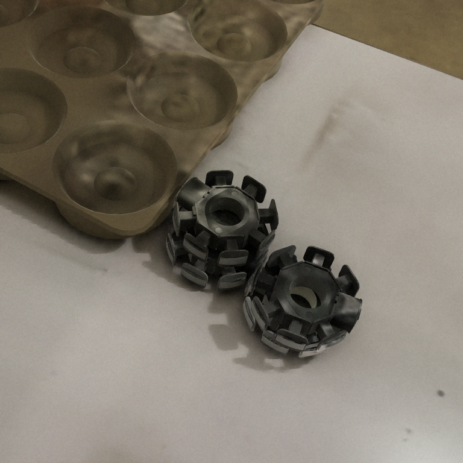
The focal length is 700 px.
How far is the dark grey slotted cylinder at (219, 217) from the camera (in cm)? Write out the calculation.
Physical span ≈ 9.0 cm
Endpoints: (175, 204), (274, 233)
Span in the image = √((274 - 175)² + (233 - 204)²) = 103 px
Distance from the camera = focal length × physical span / span in the image = 700 × 9.0 / 103 = 61.2 cm
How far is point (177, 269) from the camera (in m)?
0.588
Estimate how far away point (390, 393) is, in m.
0.550
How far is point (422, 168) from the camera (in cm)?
69.5
